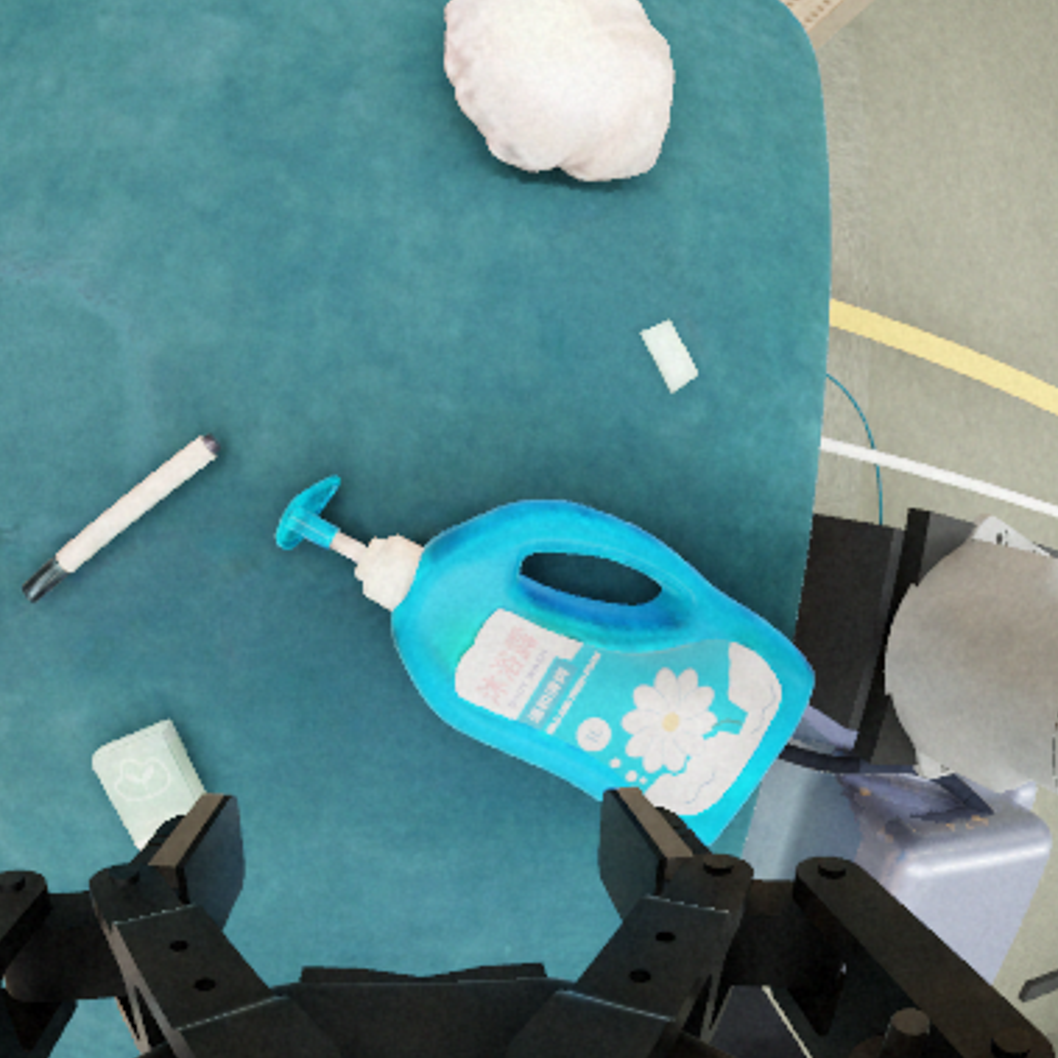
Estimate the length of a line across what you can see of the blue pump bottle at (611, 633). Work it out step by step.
Physical span ≈ 12.9 cm
Edge pixels: (544, 768), (658, 540)
Span in pixels = √((658 - 544)² + (768 - 540)²) = 255 px
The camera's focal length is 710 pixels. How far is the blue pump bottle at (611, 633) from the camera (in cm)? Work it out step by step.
Depth = focal length × physical span / span in pixels = 710 × 12.9 / 255 = 35.9 cm
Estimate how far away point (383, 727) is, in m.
0.405
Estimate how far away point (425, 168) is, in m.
0.342
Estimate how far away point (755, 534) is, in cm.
39.4
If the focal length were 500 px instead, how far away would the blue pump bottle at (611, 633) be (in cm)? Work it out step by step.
Depth = focal length × physical span / span in pixels = 500 × 12.9 / 255 = 25.3 cm
